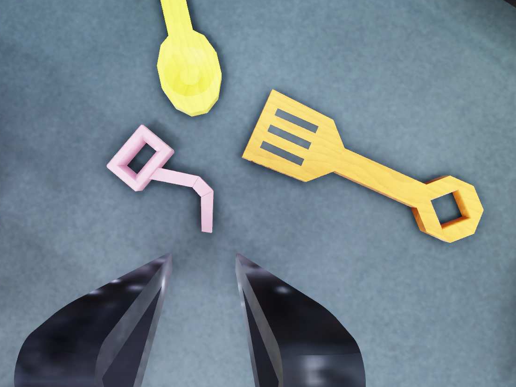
Work out how the tool tip must move in its own frame to touch the turner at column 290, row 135. In inches, please. Return JSON. Use signs: + is left and down and forward.
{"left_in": -1.8, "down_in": -1.5, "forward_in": 2.1}
how much do i slide the jaws over and up or down so they're lined up on the hook
In inches, please. Return JSON. Positive means left and down.
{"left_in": 1.8, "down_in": -1.0}
How far above or below the gripper's pointing line does the spoon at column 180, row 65 sit in the in-hand camera? In inches, please. Return JSON. Count down as positive.
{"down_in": -2.9}
